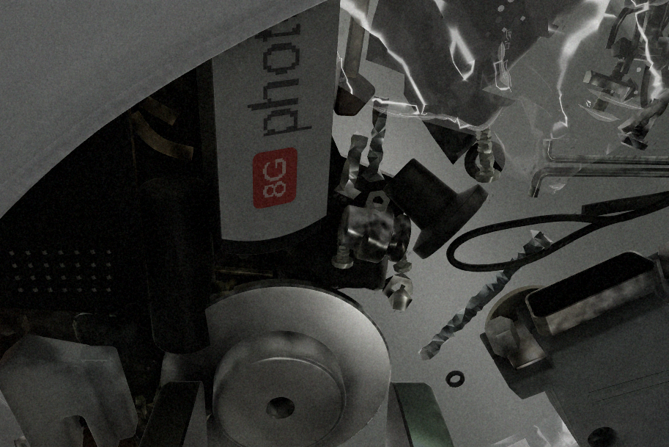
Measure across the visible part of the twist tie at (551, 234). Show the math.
Real size: about 3.5 cm
Edges: (447, 257), (636, 217)
Size in pixels = sqrt((636 - 447)^2 + (257 - 217)^2) = 193 px
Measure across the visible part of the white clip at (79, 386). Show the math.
Real size: about 2.0 cm
Edges: (16, 420), (121, 365)
Size in pixels = sqrt((121 - 16)^2 + (420 - 365)^2) = 119 px
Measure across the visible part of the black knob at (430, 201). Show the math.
Real size: about 1.4 cm
Edges: (400, 171), (459, 230)
Size in pixels = sqrt((459 - 400)^2 + (230 - 171)^2) = 83 px
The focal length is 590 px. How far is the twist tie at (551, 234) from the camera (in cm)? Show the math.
Depth = focal length * real size / size in pixels = 590 * 3.5 / 193 = 10.7 cm
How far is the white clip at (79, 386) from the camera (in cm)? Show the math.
Depth = focal length * real size / size in pixels = 590 * 2.0 / 119 = 9.9 cm
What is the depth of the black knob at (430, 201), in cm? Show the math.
Depth = focal length * real size / size in pixels = 590 * 1.4 / 83 = 10.0 cm
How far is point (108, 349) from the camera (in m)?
0.10
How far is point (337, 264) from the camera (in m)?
0.10
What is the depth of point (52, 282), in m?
0.09
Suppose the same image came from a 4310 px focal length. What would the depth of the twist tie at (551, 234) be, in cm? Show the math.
Depth = focal length * real size / size in pixels = 4310 * 3.5 / 193 = 78.2 cm
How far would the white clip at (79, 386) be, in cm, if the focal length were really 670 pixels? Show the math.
Depth = focal length * real size / size in pixels = 670 * 2.0 / 119 = 11.3 cm
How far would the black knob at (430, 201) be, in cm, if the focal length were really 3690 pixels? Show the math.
Depth = focal length * real size / size in pixels = 3690 * 1.4 / 83 = 62.2 cm
